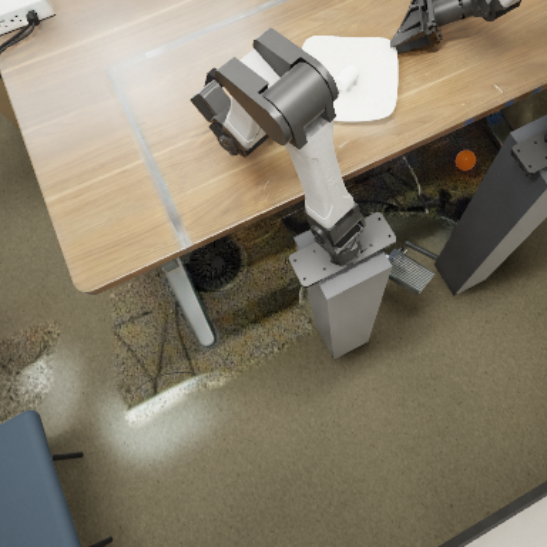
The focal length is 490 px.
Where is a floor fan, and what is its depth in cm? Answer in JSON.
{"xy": [228, 259], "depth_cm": 183.3}
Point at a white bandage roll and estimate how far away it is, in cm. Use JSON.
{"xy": [346, 76], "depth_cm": 100.9}
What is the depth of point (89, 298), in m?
1.812
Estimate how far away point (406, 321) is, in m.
1.778
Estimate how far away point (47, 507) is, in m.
1.190
